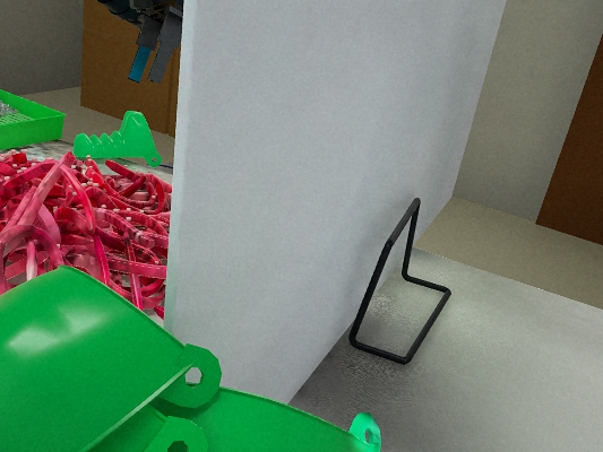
Query: Order the green ridged plastic shell at (135, 141) and the spot at pixel (60, 327) by distance to the camera: which is closest?
Result: The spot at pixel (60, 327)
Query: Depth check: is the spot at pixel (111, 451) in front of the spot at pixel (436, 129) from the camera's point of view?
Result: Yes
Query: How do the spot at pixel (415, 24) and the spot at pixel (147, 149) compare, which is closer to the camera?
Result: The spot at pixel (415, 24)
Query: Which has the larger distance to the camera, the spot at pixel (238, 180) or the spot at pixel (350, 220)?
Result: The spot at pixel (350, 220)
Query: How far from the green ridged plastic shell at (135, 141) is the spot at pixel (436, 129) (centimeters)? Write numbers in words.
Result: Thirty-eight centimetres
